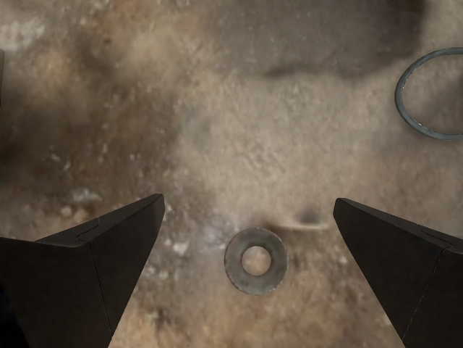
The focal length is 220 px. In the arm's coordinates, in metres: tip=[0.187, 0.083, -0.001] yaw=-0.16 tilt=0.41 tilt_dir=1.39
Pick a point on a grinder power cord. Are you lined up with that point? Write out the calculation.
Grinder power cord: at (406, 115)
Spot straight below the gripper: (239, 196)
Error right in the picture ~ 0.147 m
Error up in the picture ~ 0.076 m
Picture right, in the arm's axes = (cos(yaw), sin(yaw)) = (cos(-0.16), sin(-0.16)) = (0.987, -0.159)
Picture up, in the arm's axes = (-sin(yaw), cos(yaw)) = (0.159, 0.987)
Move = error right * picture right + error up * picture up = 0.147 * (0.987, -0.159) + 0.076 * (0.159, 0.987) = (0.157, 0.052) m
Goal = tip + move = (0.187, 0.083) + (0.157, 0.052) = (0.344, 0.135) m
Length of the move = sqrt(0.157**2 + 0.052**2) = 0.165 m
Lined up (within 0.02 m)? 0.165 >= 0.02, so no
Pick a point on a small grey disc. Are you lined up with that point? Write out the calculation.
Small grey disc: at (276, 259)
Spot straight below the gripper: (239, 196)
Error right in the picture ~ 0.033 m
Error up in the picture ~ -0.052 m
Picture right, in the arm's axes = (cos(yaw), sin(yaw)) = (cos(-0.16), sin(-0.16)) = (0.987, -0.159)
Picture up, in the arm's axes = (-sin(yaw), cos(yaw)) = (0.159, 0.987)
Move = error right * picture right + error up * picture up = 0.033 * (0.987, -0.159) + (-0.052) * (0.159, 0.987) = (0.024, -0.057) m
Goal = tip + move = (0.187, 0.083) + (0.024, -0.057) = (0.211, 0.026) m
Length of the move = sqrt(0.024**2 + (-0.057)**2) = 0.062 m
Lined up (within 0.02 m)? 0.062 >= 0.02, so no
